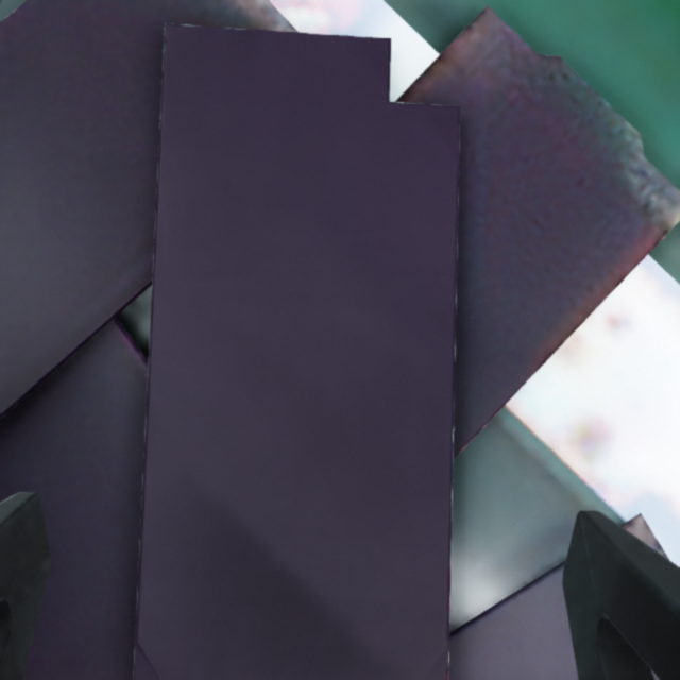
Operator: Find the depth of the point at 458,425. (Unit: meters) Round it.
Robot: The point at 458,425 sits about 0.18m away.
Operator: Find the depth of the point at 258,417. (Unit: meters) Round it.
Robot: The point at 258,417 sits about 0.16m away.
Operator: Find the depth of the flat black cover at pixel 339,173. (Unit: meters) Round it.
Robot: The flat black cover at pixel 339,173 sits about 0.17m away.
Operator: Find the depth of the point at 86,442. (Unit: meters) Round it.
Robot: The point at 86,442 sits about 0.17m away.
